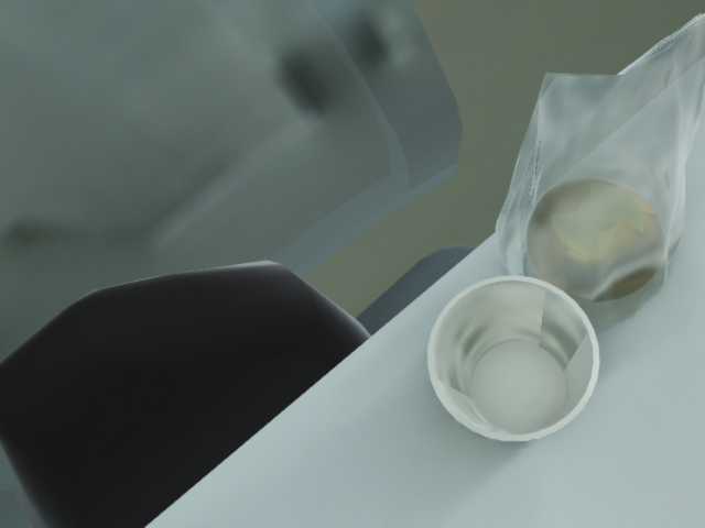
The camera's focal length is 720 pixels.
Report the point-to-point distance between the spot at pixel 635,320 and the spot at pixel 643,499.
A) 4.8 cm
B) 15.2 cm
C) 8.5 cm
D) 2.7 cm
C
From this vantage point, how far off is the clear plastic bag located at 559,216?
A) 53.8 cm
B) 26.9 cm
B
Let me know the depth of the white paper cup located at 478,363.
A) 36.7 cm
B) 55.6 cm
A
What's the distance to the spot at pixel 262,482 from the camera position?
A) 38.0 cm
B) 182.1 cm
C) 83.2 cm
A
